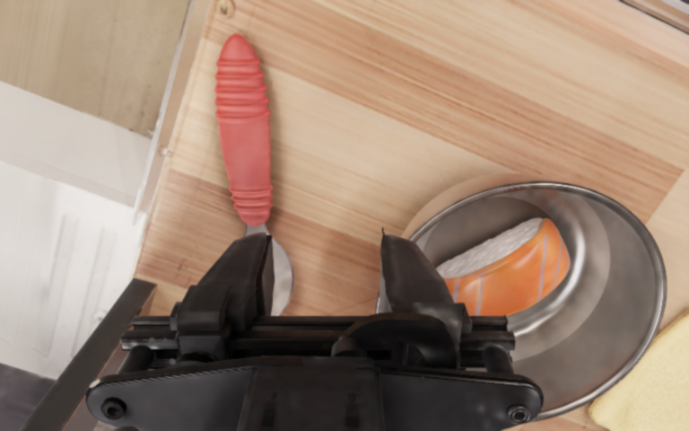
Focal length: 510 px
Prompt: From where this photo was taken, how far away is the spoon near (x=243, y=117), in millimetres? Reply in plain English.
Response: Seen from the camera, the spoon near (x=243, y=117) lies at a depth of 210 millimeters.

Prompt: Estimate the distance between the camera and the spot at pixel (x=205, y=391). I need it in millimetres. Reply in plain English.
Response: The spot at pixel (x=205, y=391) lies at roughly 112 millimeters from the camera.

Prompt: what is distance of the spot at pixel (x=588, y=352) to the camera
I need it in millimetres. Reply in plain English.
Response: The spot at pixel (x=588, y=352) is at a depth of 238 millimeters.

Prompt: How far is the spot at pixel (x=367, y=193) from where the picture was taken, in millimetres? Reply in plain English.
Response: The scene depth at the spot at pixel (x=367, y=193) is 237 millimeters.

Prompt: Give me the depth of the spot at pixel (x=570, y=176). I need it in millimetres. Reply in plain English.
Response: The image puts the spot at pixel (x=570, y=176) at a depth of 233 millimeters.

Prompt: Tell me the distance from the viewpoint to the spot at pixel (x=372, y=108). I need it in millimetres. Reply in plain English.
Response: In this image, the depth of the spot at pixel (x=372, y=108) is roughly 221 millimeters.

